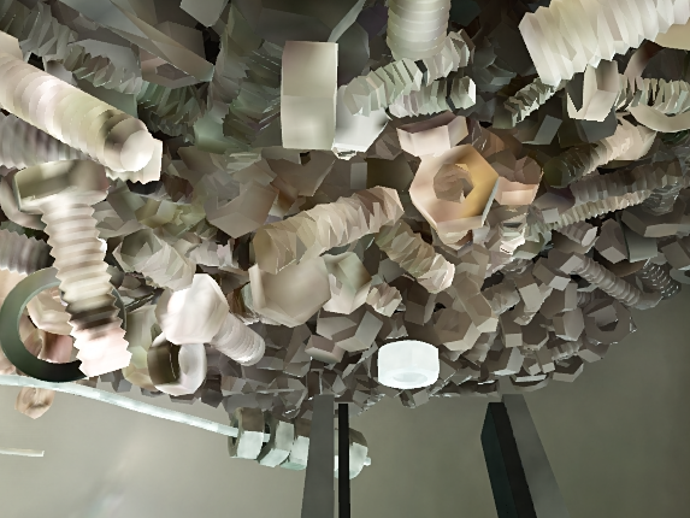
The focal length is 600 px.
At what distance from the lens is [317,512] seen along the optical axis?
101mm

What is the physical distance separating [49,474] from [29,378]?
9.1cm

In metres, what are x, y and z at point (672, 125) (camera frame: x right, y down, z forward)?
(0.059, -0.024, 0.109)

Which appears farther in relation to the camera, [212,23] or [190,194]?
[190,194]

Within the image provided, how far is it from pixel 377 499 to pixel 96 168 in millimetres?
208

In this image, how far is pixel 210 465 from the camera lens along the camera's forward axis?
0.790ft

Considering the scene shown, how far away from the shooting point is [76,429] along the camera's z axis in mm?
219

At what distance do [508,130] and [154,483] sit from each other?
0.616ft

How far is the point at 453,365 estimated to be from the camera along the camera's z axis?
183 mm

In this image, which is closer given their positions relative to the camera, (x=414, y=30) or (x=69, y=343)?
(x=414, y=30)

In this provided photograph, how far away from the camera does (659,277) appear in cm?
17.2

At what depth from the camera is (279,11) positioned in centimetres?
7.4

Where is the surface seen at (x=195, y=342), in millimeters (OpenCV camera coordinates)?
(-26, 15, 106)

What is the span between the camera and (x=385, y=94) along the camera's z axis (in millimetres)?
83

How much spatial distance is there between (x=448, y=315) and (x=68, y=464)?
0.512 ft

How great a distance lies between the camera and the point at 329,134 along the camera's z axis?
2.98 inches

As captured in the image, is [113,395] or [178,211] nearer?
[178,211]
